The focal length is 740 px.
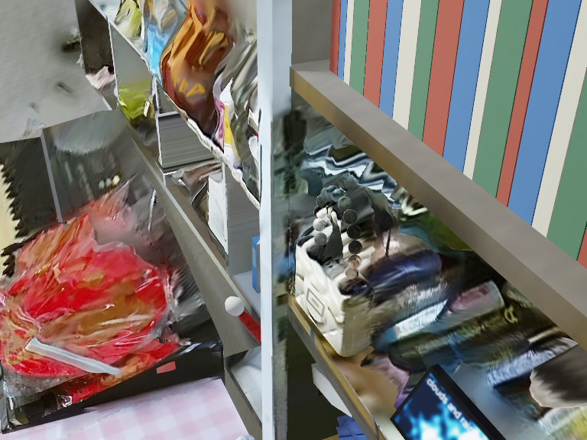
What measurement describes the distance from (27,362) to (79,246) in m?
0.313

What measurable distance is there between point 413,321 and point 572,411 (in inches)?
7.09

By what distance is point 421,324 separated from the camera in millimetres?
684

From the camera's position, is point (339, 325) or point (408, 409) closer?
point (408, 409)

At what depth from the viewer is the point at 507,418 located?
637 mm

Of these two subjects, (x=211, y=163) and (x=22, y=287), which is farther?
(x=211, y=163)

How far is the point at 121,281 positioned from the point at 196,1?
53.7 cm

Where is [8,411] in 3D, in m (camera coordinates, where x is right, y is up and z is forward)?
(-0.428, -0.287, 1.106)

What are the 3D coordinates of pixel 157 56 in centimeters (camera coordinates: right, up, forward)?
(-28.5, 34.3, 154.5)

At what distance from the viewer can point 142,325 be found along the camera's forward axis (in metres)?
1.205

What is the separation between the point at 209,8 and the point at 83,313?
1.908 ft

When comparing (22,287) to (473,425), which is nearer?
(473,425)

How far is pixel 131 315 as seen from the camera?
123.5 cm

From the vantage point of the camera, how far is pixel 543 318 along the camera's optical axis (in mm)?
542

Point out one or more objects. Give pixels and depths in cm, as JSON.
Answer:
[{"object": "red stick", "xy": [254, 328], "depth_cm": 113.2}, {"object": "cream handbag", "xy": [345, 315], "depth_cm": 74.1}]

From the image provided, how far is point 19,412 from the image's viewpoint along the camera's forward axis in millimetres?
1104

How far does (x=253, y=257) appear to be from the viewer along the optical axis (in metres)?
1.339

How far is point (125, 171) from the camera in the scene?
1.632 meters
